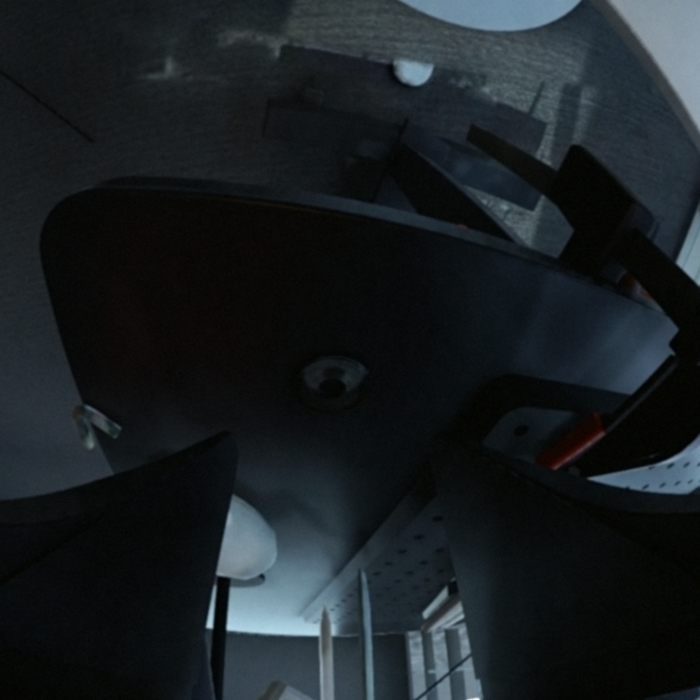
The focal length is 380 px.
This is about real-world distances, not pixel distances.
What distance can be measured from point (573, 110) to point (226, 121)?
0.849 metres

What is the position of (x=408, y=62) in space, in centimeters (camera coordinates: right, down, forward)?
(13.8, -63.7, 68.0)

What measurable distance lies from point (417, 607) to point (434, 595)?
0.212 ft

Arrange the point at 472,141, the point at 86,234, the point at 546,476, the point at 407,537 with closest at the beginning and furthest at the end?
the point at 546,476, the point at 86,234, the point at 407,537, the point at 472,141

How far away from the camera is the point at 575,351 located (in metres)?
0.121

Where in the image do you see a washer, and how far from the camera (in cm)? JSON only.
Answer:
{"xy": [333, 402], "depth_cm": 12.6}

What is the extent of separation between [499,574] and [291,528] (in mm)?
162

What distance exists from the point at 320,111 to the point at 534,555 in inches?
32.23

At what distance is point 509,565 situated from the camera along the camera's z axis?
0.060 m

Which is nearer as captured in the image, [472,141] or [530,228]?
[472,141]

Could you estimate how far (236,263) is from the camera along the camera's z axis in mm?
92

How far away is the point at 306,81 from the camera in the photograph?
70.1 cm

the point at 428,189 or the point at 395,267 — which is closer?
the point at 395,267

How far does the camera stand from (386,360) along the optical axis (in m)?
0.118

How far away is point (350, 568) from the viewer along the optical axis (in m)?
0.251

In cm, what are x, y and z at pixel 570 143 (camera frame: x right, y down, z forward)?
(58.1, -54.7, 79.8)

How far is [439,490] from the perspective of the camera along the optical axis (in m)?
0.103

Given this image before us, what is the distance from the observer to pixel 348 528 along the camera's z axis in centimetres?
20.4
